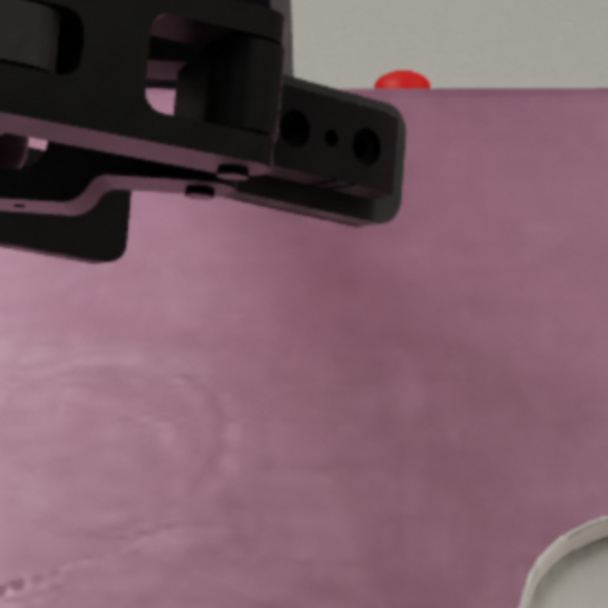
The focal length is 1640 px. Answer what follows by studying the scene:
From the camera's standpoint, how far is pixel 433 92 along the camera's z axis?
639mm

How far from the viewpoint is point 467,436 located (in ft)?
1.614

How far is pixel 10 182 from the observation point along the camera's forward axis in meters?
0.267

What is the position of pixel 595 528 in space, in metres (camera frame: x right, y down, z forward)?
(0.055, 0.042, 0.314)

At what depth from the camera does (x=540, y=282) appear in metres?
0.548

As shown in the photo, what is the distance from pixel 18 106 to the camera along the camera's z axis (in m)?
0.230

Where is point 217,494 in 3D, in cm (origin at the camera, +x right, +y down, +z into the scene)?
(-2.5, 5.5, 47.5)

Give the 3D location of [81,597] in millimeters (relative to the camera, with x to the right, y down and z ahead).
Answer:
(-61, 81, 446)

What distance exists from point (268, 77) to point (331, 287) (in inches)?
11.72

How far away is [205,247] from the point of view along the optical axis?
22.34 inches

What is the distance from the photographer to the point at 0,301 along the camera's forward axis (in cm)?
54.8

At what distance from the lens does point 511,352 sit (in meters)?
0.521

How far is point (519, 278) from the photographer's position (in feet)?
1.803
